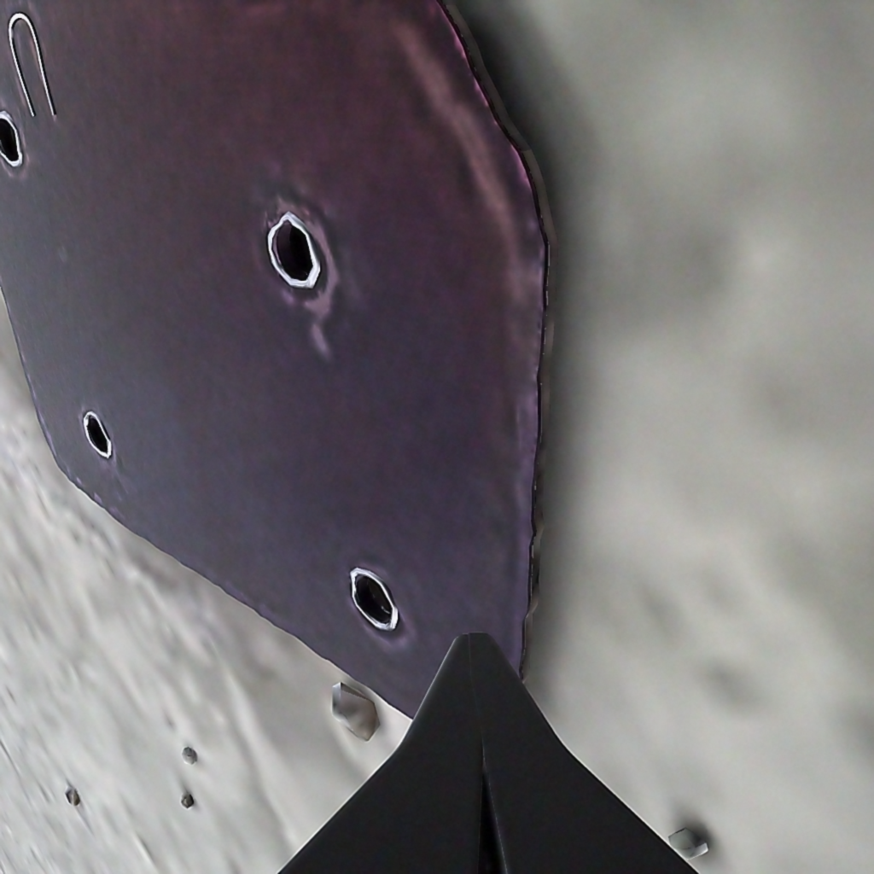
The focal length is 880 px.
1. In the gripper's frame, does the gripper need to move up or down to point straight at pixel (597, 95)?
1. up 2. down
1. up
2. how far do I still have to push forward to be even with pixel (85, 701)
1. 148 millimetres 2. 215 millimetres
2. 215 millimetres
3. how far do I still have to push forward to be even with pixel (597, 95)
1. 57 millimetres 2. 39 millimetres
2. 39 millimetres
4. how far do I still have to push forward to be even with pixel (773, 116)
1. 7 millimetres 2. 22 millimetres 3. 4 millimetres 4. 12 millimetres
2. 22 millimetres
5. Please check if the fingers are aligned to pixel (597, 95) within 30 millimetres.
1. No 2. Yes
1. No
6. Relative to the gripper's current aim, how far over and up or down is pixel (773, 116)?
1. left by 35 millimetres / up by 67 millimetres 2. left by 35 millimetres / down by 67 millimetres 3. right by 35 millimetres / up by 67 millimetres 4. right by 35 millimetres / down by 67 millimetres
3. right by 35 millimetres / up by 67 millimetres
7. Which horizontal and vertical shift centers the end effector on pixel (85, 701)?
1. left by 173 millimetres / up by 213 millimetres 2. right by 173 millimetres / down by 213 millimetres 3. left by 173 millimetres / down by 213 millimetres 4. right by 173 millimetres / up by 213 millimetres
3. left by 173 millimetres / down by 213 millimetres
